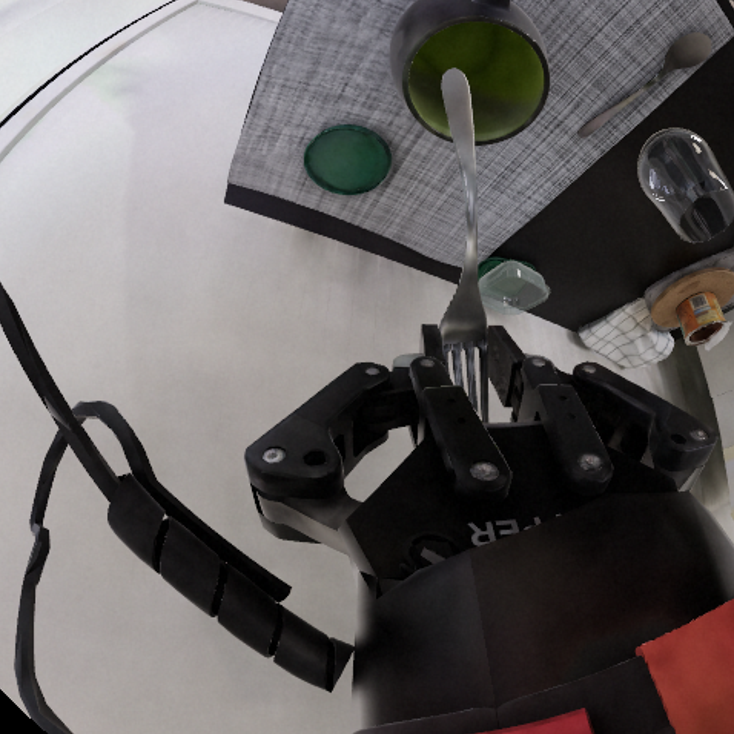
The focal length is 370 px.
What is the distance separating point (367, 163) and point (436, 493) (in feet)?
1.134

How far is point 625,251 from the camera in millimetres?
412

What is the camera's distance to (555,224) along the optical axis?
0.390m

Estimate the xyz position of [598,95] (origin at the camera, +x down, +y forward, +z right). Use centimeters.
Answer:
(-23.9, 22.5, 20.6)

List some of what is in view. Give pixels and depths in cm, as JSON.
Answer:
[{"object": "small food container", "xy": [521, 289], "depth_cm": 50.4}, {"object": "round board", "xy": [711, 283], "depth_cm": 41.1}, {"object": "fork", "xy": [459, 327], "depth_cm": 16.2}, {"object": "white checked towel", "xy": [630, 324], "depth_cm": 56.4}, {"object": "dark mug", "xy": [504, 36], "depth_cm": 18.7}, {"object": "clear stemless glass", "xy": [684, 201], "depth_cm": 21.1}]

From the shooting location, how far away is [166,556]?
0.192ft

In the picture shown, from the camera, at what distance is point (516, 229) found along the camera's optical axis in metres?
0.402

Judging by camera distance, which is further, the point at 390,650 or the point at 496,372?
the point at 496,372

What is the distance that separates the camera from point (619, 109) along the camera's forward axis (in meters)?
0.226

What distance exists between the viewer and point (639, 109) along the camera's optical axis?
8.83 inches

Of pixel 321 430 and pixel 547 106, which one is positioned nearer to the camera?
pixel 321 430

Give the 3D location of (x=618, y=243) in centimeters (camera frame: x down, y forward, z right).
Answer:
(-15.7, 40.1, 33.5)

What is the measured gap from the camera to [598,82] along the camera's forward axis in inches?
8.38

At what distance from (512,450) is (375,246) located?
0.411 metres

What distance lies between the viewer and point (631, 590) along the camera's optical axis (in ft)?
0.093

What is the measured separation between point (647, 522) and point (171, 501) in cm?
8.4

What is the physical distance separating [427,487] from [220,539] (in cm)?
4.6

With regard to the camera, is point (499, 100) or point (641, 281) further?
point (641, 281)
